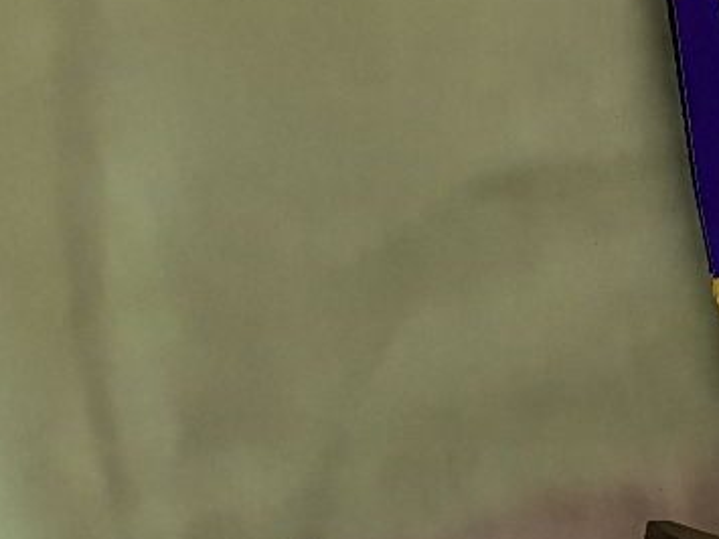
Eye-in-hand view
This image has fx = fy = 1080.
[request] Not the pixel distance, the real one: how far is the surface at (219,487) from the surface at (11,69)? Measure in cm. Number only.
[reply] 7.1
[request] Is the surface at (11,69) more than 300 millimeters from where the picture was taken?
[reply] no
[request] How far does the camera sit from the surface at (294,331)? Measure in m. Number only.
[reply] 0.169
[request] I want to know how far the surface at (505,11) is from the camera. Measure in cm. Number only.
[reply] 15.4
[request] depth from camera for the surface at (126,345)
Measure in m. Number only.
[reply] 0.172
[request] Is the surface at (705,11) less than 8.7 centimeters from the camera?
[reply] no
